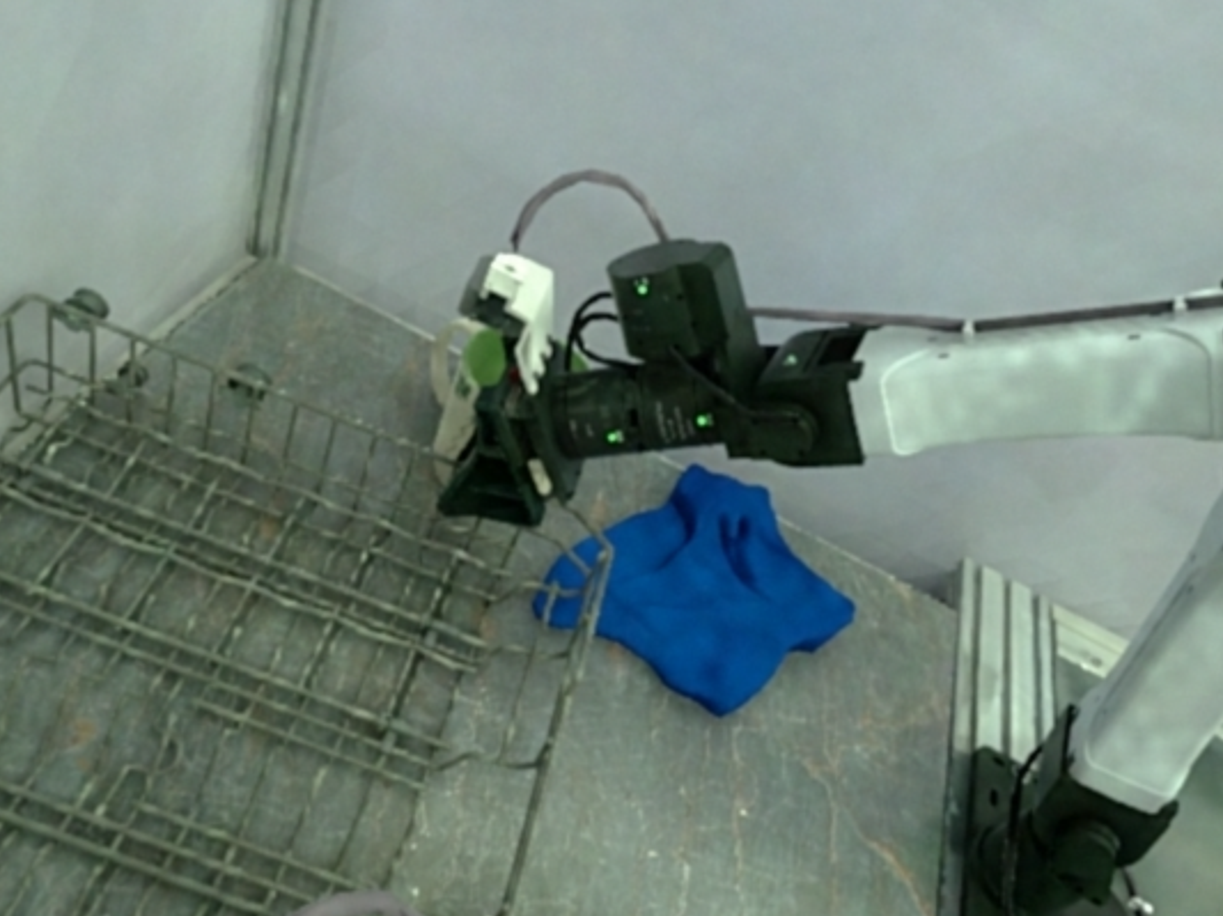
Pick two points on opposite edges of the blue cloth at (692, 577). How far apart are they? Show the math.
Real size ~ 17.0 cm
Opposite edges: (642, 512), (769, 679)
Apparent size = sqrt((769 - 642)**2 + (679 - 512)**2) = 210 px
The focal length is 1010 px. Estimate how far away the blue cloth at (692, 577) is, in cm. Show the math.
Depth = focal length * real size / apparent size = 1010 * 17.0 / 210 = 81.8 cm
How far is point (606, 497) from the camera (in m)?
0.872
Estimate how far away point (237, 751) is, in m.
0.615
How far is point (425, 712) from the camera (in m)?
0.674
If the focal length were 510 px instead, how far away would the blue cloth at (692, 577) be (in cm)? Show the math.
Depth = focal length * real size / apparent size = 510 * 17.0 / 210 = 41.3 cm
